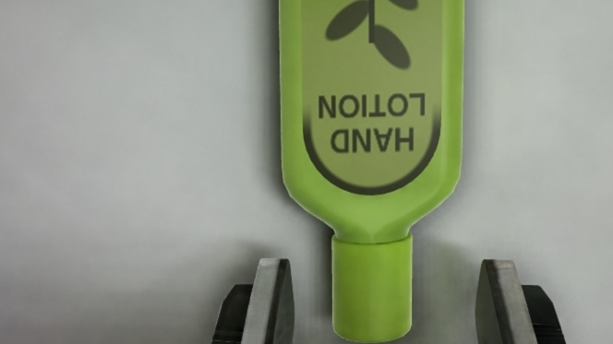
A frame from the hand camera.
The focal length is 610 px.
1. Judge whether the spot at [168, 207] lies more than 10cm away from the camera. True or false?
true
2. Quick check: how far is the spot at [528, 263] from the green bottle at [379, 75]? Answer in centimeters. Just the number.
6.6
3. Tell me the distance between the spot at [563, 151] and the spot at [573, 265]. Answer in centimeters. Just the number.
3.0
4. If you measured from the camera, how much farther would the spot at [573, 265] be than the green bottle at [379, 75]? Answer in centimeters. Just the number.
2.2
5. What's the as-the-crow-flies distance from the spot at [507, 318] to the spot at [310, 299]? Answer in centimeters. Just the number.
6.0
